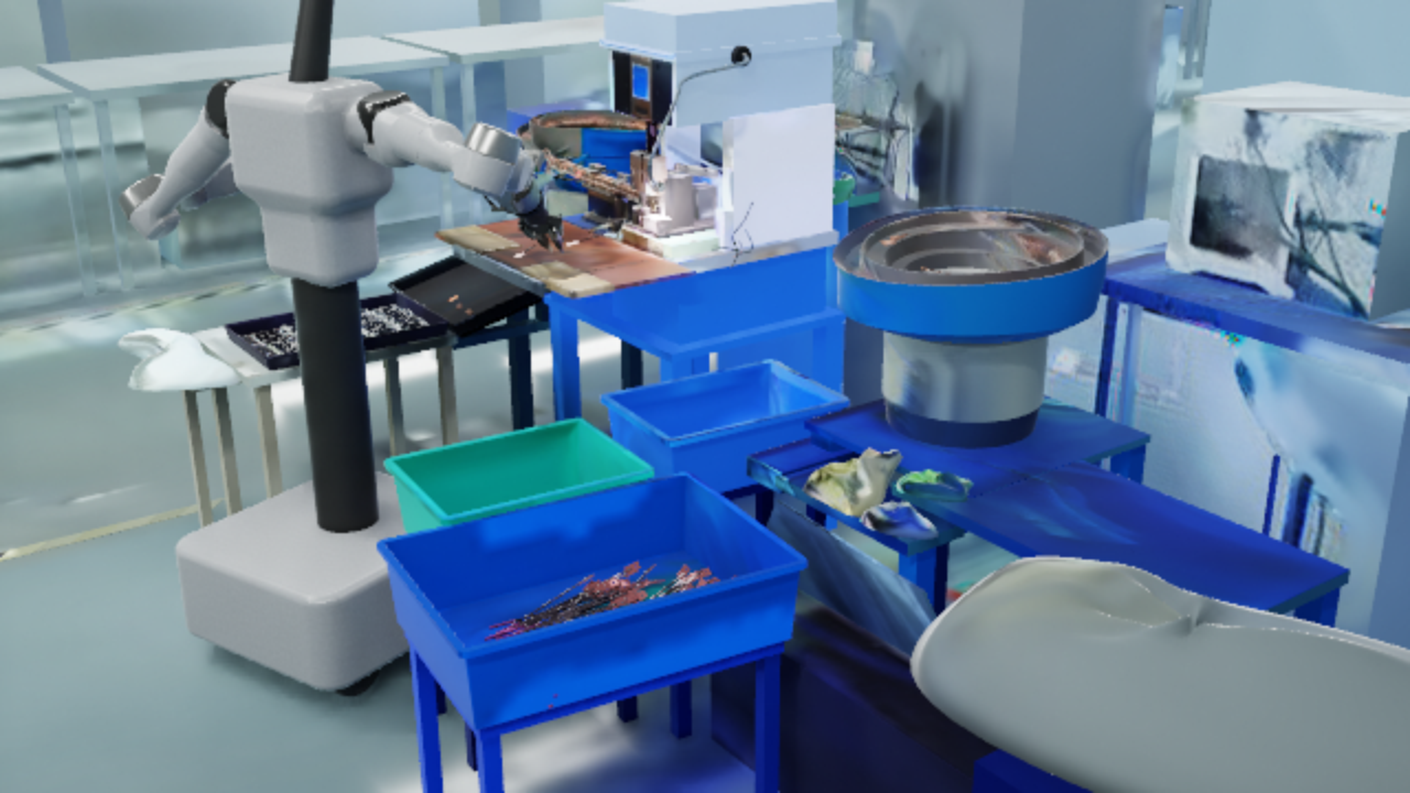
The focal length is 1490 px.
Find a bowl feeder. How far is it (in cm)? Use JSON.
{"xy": [979, 375], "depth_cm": 272.1}
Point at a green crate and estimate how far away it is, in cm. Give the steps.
Location: (437, 498)
Edges: (399, 495), (625, 447)
Span in pixels = sqrt((625 - 399)^2 + (495 - 447)^2) = 231 px
Physical span: about 42.9 cm
Distance = focal length * physical span / span in pixels = 1490 * 42.9 / 231 = 276.7 cm
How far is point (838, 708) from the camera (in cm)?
250.1
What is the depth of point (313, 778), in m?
2.755
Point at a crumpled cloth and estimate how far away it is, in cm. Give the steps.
Location: (933, 487)
Edges: (901, 479), (969, 490)
Span in pixels = sqrt((969 - 901)^2 + (490 - 479)^2) = 69 px
Physical span: about 11.9 cm
Distance = focal length * physical span / span in pixels = 1490 * 11.9 / 69 = 257.0 cm
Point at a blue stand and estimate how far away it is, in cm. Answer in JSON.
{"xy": [428, 745], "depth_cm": 259.6}
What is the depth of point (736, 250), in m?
3.228
